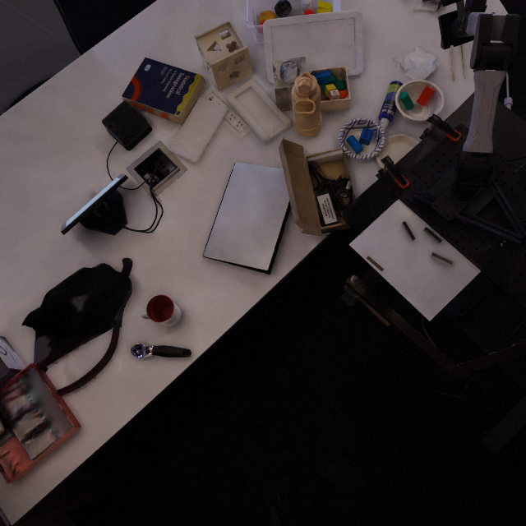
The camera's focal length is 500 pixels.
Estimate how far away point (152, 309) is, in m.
1.519
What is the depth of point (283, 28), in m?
1.716
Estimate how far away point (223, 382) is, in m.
2.249
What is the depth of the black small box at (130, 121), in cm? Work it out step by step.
Real size: about 12.8 cm
Edges: (114, 138), (140, 112)
Size in pixels = sqrt((140 - 114)^2 + (138 - 112)^2) = 37 px
Distance from the camera = focal length * real size / size in pixels = 500 * 12.8 / 37 = 173.0 cm
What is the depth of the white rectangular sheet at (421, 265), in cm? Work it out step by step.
Real size: about 30.0 cm
Edges: (374, 220), (454, 296)
Size in pixels = sqrt((454 - 374)^2 + (296 - 220)^2) = 110 px
Distance from the camera = focal length * real size / size in pixels = 500 * 30.0 / 110 = 136.4 cm
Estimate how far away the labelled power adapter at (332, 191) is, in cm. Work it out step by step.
Real size: about 11.6 cm
Edges: (315, 195), (351, 187)
Size in pixels = sqrt((351 - 315)^2 + (195 - 187)^2) = 37 px
Distance from the camera = focal length * real size / size in pixels = 500 * 11.6 / 37 = 156.8 cm
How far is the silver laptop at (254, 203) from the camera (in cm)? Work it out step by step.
Real size: about 34.8 cm
Edges: (236, 266), (266, 167)
Size in pixels = sqrt((266 - 236)^2 + (266 - 167)^2) = 103 px
Distance from the camera = focal length * real size / size in pixels = 500 * 34.8 / 103 = 168.9 cm
